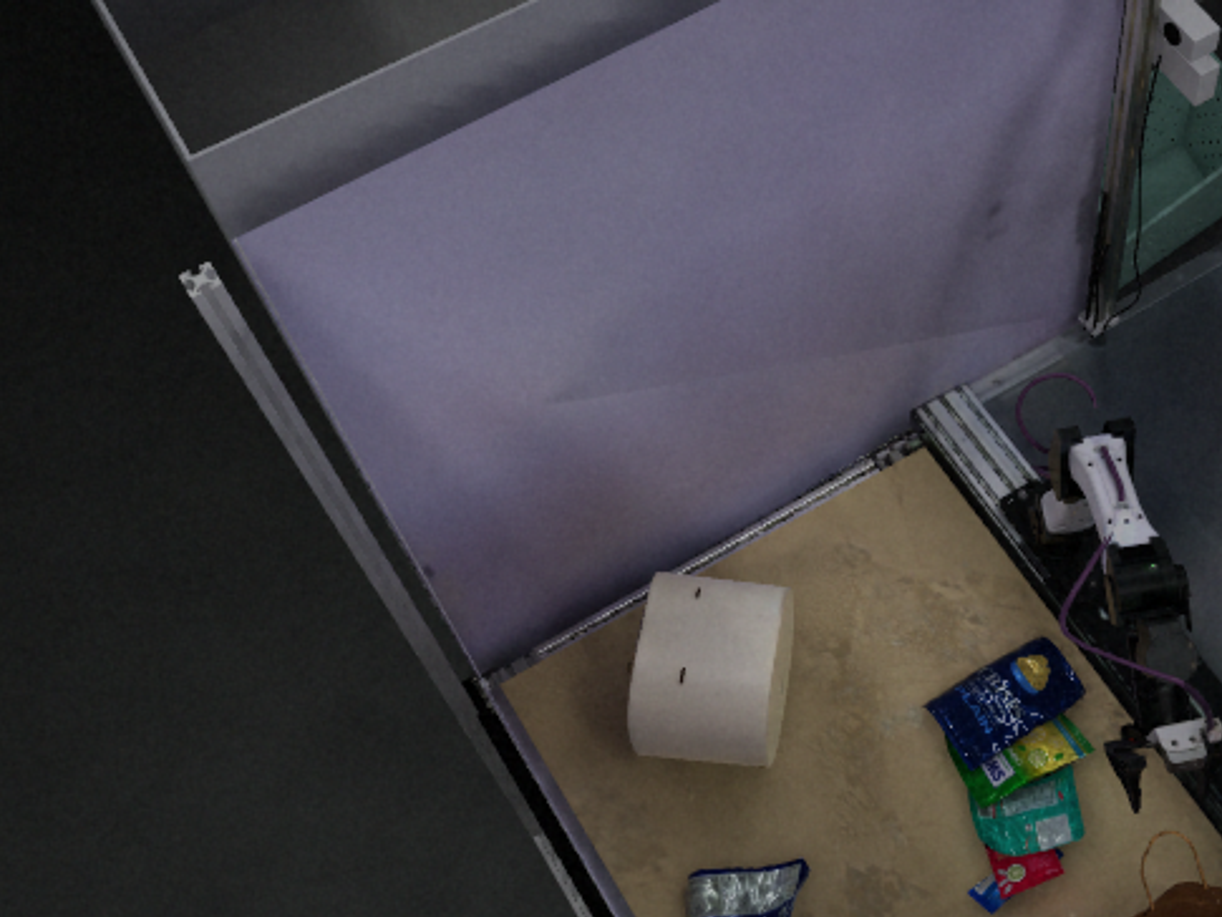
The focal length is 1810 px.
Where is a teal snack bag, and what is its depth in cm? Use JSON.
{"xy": [1004, 822], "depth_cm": 236.6}
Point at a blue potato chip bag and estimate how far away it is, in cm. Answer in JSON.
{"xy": [976, 701], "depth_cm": 241.9}
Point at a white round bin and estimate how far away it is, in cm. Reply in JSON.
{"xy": [726, 648], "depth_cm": 223.8}
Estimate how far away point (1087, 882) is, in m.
2.35
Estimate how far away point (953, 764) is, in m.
2.43
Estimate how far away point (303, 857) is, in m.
3.18
